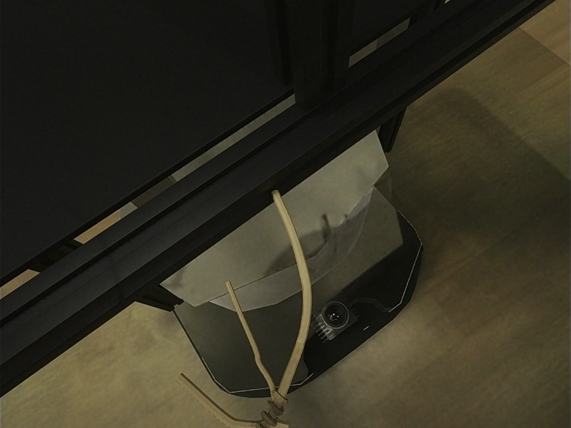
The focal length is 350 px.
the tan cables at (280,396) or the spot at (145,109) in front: the tan cables at (280,396)
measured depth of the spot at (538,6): 24.2cm
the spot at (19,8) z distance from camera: 24.3cm
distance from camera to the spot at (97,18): 23.3cm
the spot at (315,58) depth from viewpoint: 16.6cm
